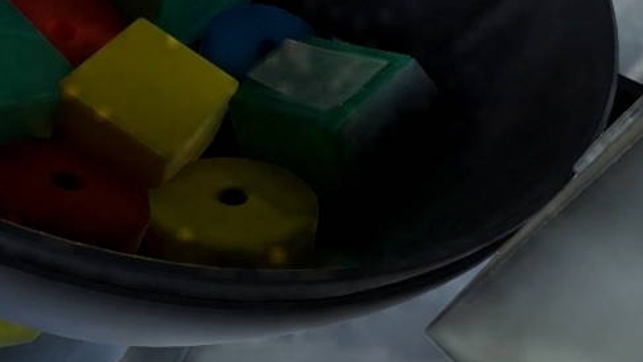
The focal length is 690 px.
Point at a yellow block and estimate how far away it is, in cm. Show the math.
Pixel: (174, 99)
Opposite edges: (103, 160), (181, 43)
Size in the image = sqrt((181 - 103)**2 + (160 - 43)**2) = 141 px
Physical size ~ 3.1 cm
Distance from the camera = focal length * physical size / size in the image = 690 * 3.1 / 141 = 15.2 cm
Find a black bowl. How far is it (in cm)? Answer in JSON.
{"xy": [141, 325], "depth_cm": 8.4}
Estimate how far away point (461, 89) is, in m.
0.163
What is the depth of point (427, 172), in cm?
15.1
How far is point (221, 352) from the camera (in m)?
0.155
